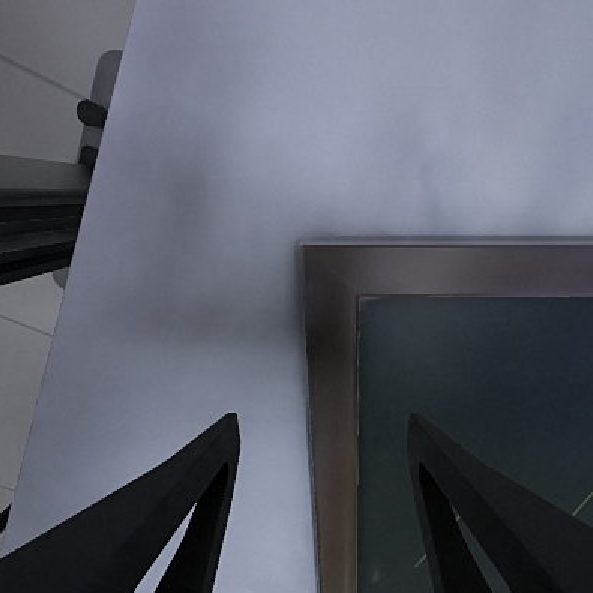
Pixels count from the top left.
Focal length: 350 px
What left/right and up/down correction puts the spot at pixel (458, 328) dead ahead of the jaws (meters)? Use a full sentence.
To center the spot at pixel (458, 328) on the tool axis, the gripper moves 0.066 m to the right and 0.003 m up.
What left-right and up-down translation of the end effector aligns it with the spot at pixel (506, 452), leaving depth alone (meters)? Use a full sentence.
Aligning the claw with the spot at pixel (506, 452) in the tool frame takes 0.102 m to the right and 0.072 m down.
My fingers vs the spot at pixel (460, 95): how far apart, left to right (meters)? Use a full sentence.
The left/right displacement of the spot at pixel (460, 95) relative to the tool tip is 0.057 m to the right.
